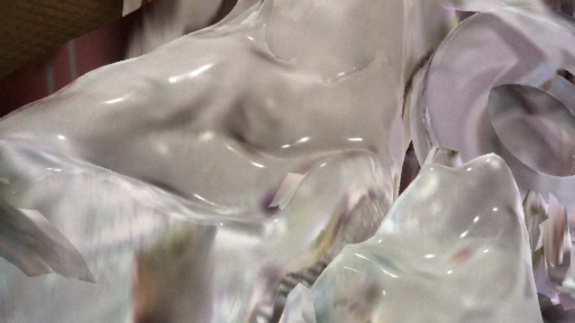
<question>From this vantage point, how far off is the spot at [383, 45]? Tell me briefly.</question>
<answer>I'd say 54.8 centimeters.</answer>
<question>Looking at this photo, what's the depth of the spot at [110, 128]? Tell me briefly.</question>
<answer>51.7 centimeters.</answer>
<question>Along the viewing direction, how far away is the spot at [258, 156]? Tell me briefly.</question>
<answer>Roughly 52.4 centimeters from the viewpoint.</answer>
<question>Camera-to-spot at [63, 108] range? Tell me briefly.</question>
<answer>That's 52.0 centimeters.</answer>
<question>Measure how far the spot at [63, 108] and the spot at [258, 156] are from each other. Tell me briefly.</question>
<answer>About 5.0 centimeters, straight-line.</answer>
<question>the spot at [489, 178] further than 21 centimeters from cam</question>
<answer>Yes.</answer>
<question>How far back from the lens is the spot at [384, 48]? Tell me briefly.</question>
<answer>Looks like 54.9 centimeters.</answer>
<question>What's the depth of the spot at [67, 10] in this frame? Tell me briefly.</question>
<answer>Maybe 57.4 centimeters.</answer>
